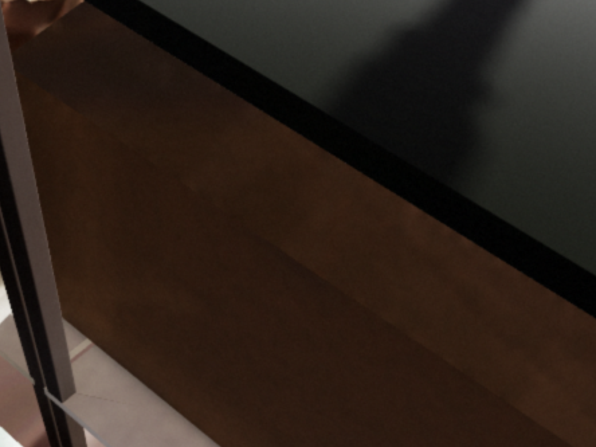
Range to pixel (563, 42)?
Around 16.8 in.
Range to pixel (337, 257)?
Around 24.9 in.
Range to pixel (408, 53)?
Around 15.4 in.
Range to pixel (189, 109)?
Around 29.1 in.
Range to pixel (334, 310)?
Around 24.7 in.
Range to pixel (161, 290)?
Around 31.6 in.
